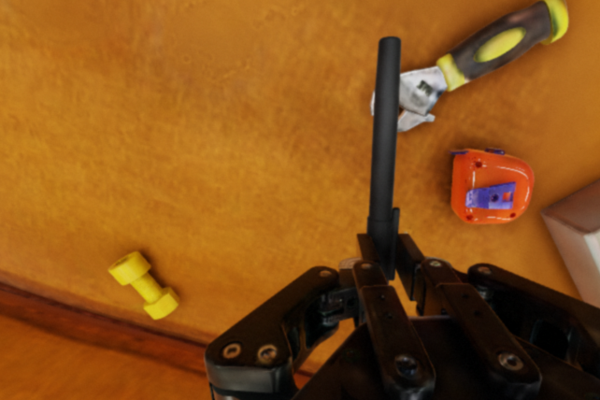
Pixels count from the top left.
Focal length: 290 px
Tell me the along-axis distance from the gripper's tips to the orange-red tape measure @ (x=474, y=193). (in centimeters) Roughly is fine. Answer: approx. 5 centimeters
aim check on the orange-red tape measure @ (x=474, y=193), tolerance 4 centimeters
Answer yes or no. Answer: no
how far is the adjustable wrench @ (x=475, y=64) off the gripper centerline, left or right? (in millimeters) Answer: 70 millimeters right
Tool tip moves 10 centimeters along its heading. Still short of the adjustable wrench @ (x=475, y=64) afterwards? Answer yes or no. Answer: no
